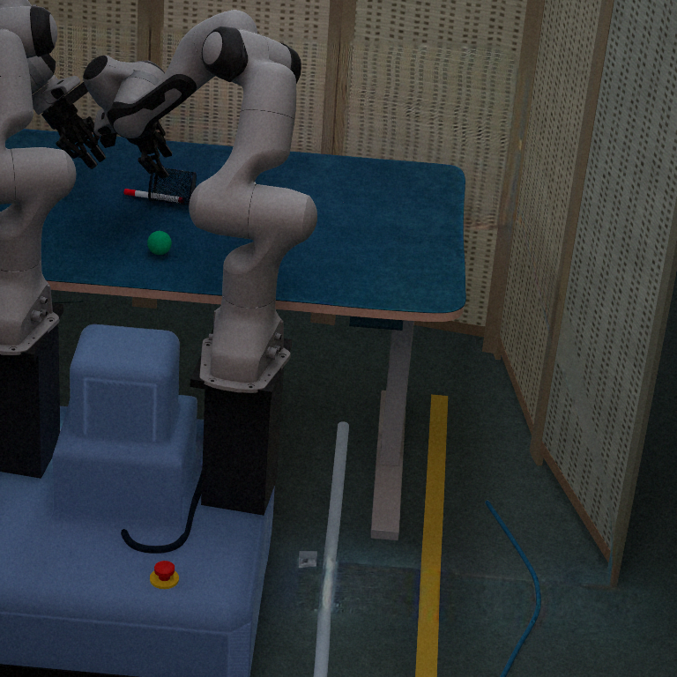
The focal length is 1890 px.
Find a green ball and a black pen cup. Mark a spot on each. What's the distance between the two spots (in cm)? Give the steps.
Green ball: at (163, 245), depth ≈ 425.1 cm
Black pen cup: at (179, 174), depth ≈ 449.6 cm
Offset across the image ≈ 18.0 cm
Depth offset = 449.6 - 425.1 = 24.5 cm
Distance = sqrt(offset across the image^2 + depth offset^2) = sqrt(18.0^2 + 24.5^2) = 30.4 cm
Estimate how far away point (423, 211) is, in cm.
453.9
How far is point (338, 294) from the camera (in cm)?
418.9
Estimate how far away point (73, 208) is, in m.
4.44
